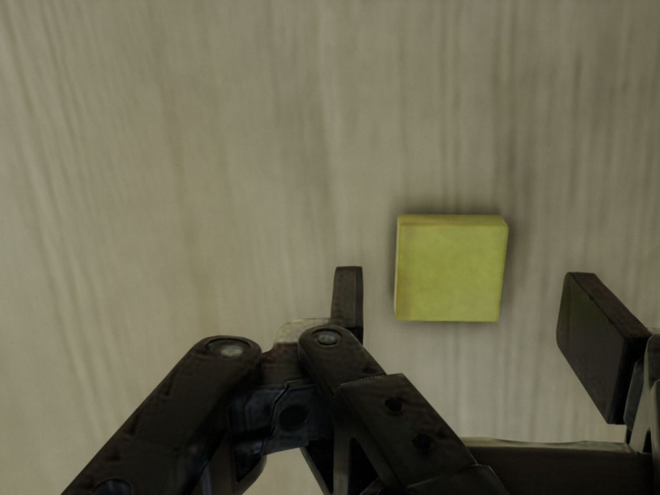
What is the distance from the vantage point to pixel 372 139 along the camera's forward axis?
0.589ft

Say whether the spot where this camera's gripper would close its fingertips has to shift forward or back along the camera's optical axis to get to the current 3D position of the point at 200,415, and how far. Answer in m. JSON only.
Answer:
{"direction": "back", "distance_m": 0.072}

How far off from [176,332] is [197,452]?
0.11 m

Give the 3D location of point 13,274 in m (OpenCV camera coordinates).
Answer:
(-0.102, 0.009, 0.199)

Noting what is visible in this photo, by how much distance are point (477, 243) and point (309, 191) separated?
0.171 ft

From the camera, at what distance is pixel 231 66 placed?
17.3 cm

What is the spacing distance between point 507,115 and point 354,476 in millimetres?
117

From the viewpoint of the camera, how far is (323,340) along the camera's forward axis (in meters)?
0.12

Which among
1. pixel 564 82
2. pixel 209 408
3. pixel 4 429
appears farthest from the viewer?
pixel 4 429

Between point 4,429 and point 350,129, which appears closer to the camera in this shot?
point 350,129

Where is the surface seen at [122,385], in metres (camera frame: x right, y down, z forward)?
(-0.072, 0.048, 0.213)

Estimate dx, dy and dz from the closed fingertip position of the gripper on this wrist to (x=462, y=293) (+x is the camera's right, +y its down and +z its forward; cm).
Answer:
(0.5, 0.1, 1.5)

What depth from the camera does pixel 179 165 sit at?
0.18m

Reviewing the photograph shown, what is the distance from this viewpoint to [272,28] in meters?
0.17

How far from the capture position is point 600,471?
0.293 feet

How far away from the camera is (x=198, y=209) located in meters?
0.19

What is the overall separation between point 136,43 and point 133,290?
3.02 inches

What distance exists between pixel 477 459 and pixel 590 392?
0.215ft

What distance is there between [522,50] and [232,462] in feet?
0.43

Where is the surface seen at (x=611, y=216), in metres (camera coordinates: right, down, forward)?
(0.085, -0.009, 0.186)

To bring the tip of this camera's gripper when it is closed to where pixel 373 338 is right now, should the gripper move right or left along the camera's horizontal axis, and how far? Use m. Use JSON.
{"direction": "left", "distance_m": 0.021}

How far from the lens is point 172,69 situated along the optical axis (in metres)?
0.17

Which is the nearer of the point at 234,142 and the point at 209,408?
the point at 209,408

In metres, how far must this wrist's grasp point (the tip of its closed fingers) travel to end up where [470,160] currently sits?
0.04

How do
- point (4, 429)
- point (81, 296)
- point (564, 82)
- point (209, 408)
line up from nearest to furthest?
point (209, 408)
point (564, 82)
point (81, 296)
point (4, 429)

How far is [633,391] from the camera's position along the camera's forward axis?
12.4 cm
